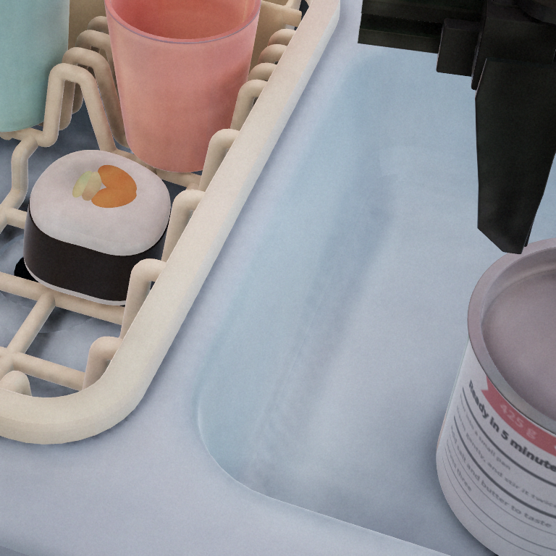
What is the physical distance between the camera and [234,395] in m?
0.297

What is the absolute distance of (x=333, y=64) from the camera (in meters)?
0.349

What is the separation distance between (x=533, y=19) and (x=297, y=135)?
0.130m

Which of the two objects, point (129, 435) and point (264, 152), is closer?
point (129, 435)

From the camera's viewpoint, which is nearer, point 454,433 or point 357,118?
point 454,433

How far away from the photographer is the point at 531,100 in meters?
0.211

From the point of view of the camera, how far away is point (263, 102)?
0.321 meters

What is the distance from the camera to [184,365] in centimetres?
27.1

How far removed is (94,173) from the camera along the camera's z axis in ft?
1.071

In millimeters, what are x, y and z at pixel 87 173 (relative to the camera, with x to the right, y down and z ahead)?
(-51, -28, 326)

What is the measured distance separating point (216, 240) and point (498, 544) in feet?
0.336

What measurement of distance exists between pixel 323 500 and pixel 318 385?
37 mm

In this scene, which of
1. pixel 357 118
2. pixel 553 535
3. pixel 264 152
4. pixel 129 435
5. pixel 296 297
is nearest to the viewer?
pixel 129 435

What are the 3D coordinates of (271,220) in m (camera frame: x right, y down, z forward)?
(-0.002, -0.014, 0.307)

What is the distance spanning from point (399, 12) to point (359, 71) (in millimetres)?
145

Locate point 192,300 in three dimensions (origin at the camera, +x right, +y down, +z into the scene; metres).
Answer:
(-0.020, 0.005, 0.280)

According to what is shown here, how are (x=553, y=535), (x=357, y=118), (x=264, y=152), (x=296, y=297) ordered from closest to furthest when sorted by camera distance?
1. (x=553, y=535)
2. (x=264, y=152)
3. (x=296, y=297)
4. (x=357, y=118)

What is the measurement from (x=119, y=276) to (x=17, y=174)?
5.9 centimetres

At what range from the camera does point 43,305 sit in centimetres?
33.8

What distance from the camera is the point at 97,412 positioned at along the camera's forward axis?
0.822 feet

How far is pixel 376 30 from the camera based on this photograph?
217 millimetres

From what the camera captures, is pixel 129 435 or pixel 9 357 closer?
pixel 129 435

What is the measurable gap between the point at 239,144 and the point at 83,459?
9.6 cm
